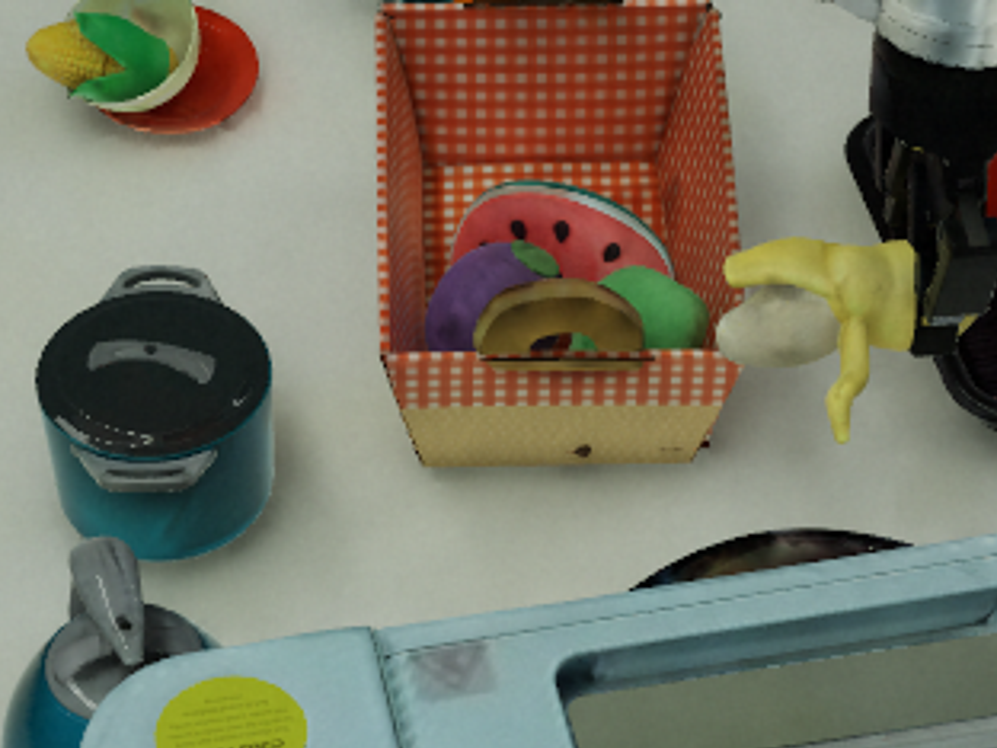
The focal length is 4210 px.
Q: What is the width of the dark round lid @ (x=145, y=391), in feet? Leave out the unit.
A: 0.4
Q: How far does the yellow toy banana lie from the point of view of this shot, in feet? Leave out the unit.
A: 6.5
